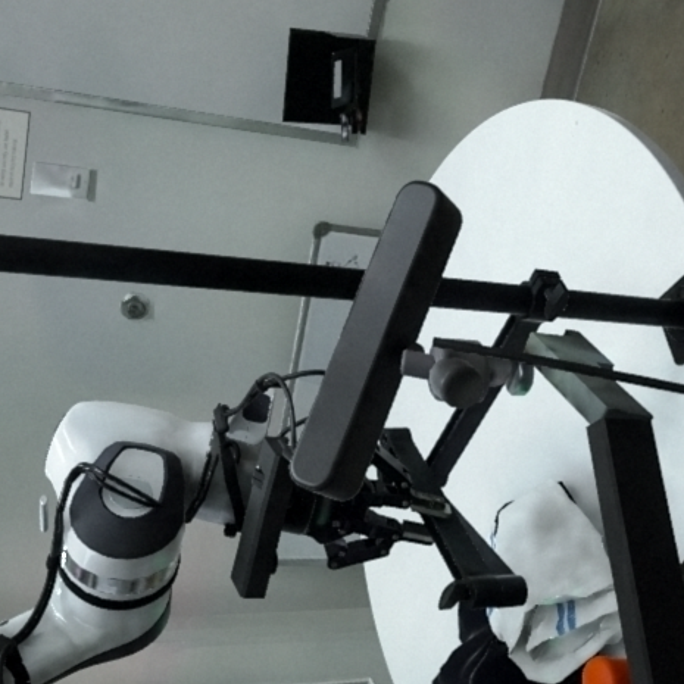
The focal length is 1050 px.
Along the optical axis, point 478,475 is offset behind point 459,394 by 0.83 m.
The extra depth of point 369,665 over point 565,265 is 1.44 m.
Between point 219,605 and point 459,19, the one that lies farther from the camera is point 219,605.
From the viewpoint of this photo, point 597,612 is 1.03 m away.
